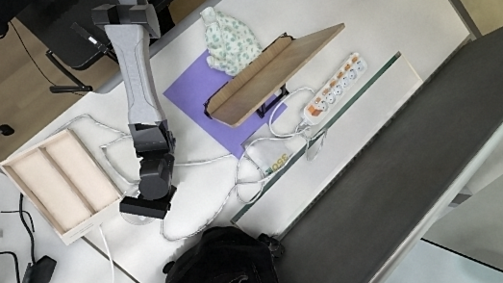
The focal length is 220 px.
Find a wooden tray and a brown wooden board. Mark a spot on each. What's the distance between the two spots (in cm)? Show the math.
Wooden tray: at (62, 159), depth ≈ 63.5 cm
Brown wooden board: at (281, 56), depth ≈ 68.7 cm
Difference in the image plane ≈ 72.9 cm
Depth difference = 68.7 − 63.5 = 5.2 cm
Total distance = √(difference in the image plane² + depth difference²) = √(72.9² + 5.2²) = 73.1 cm
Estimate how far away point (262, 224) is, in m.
0.77
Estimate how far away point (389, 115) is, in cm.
86.2
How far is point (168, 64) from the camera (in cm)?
69.7
